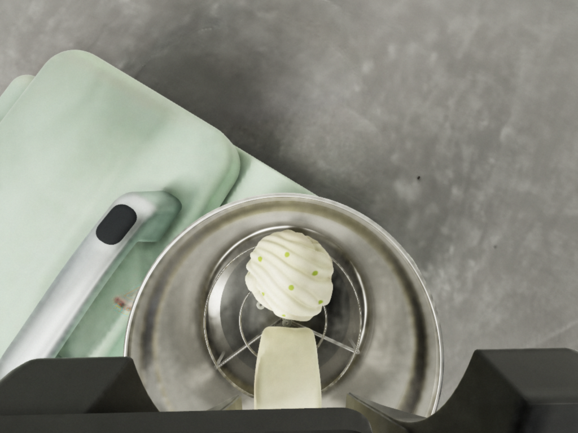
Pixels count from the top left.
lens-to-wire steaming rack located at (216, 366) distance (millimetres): 183
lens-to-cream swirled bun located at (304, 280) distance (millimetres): 157
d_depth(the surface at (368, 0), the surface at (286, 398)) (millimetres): 166
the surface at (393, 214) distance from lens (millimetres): 284
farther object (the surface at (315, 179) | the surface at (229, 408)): surface at (315, 179)
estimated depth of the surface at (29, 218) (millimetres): 191
